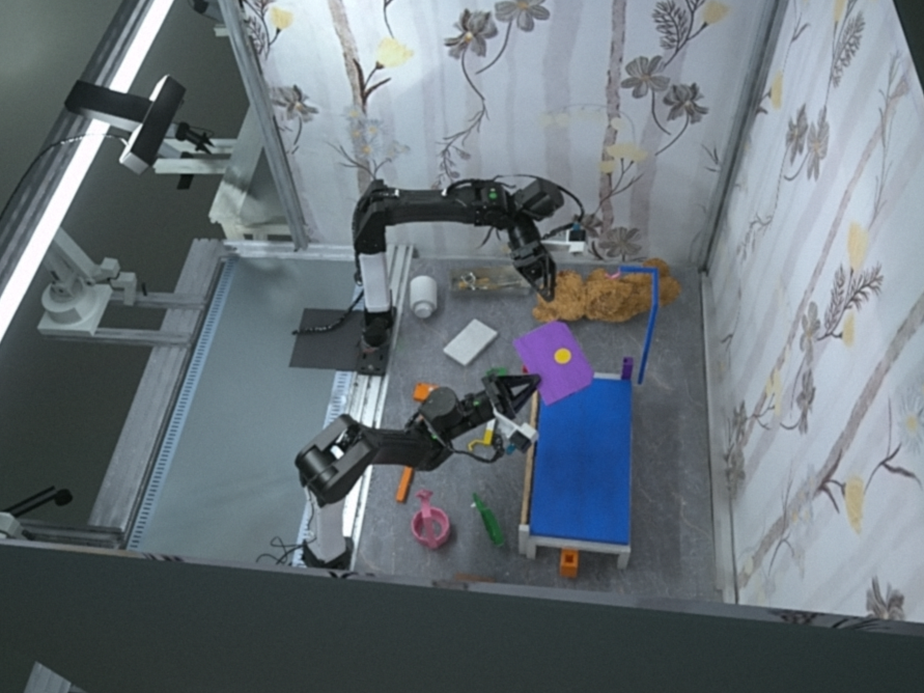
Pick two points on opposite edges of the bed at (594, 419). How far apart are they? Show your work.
Physical size ~ 20.5 cm
Edge pixels: (531, 413), (632, 424)
Size in pixels = sqrt((632 - 531)**2 + (424 - 413)**2) = 102 px
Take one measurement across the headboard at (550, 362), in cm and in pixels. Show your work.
Physical size ~ 10.3 cm
Edge pixels: (530, 374), (579, 348)
Size in pixels = sqrt((579 - 530)**2 + (374 - 348)**2) = 55 px
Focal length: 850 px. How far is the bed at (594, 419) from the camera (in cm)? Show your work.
Depth = focal length * physical size / size in pixels = 850 * 20.5 / 102 = 170.8 cm
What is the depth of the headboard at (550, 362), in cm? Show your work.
Depth = focal length * physical size / size in pixels = 850 * 10.3 / 55 = 159.2 cm
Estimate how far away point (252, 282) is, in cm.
220.3
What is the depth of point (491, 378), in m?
1.575
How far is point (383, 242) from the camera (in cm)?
170.2
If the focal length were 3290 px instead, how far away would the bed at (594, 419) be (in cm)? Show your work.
Depth = focal length * physical size / size in pixels = 3290 * 20.5 / 102 = 661.2 cm
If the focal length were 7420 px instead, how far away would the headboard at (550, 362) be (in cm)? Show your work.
Depth = focal length * physical size / size in pixels = 7420 * 10.3 / 55 = 1389.6 cm
